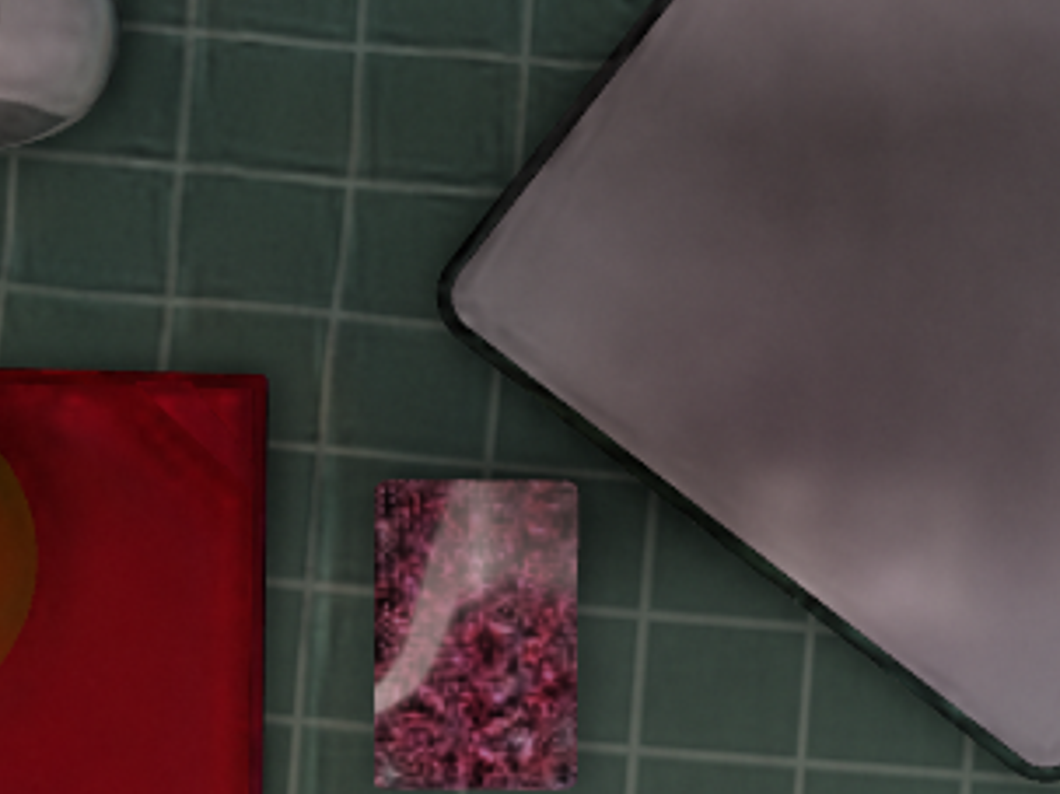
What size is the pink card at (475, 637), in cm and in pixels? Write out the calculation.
Actual size ≈ 8.7 cm
Edge pixels: (475, 480), (475, 789)
Apparent size = 789 - 480 = 309 px
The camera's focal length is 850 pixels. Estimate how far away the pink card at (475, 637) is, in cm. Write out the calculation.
Distance from the camera = focal length · actual size / apparent size = 850 · 8.7 / 309 = 23.9 cm
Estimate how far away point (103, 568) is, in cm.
23.7
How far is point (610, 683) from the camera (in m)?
0.242
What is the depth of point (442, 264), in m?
0.242
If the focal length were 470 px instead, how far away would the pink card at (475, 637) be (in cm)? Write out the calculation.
Distance from the camera = focal length · actual size / apparent size = 470 · 8.7 / 309 = 13.2 cm
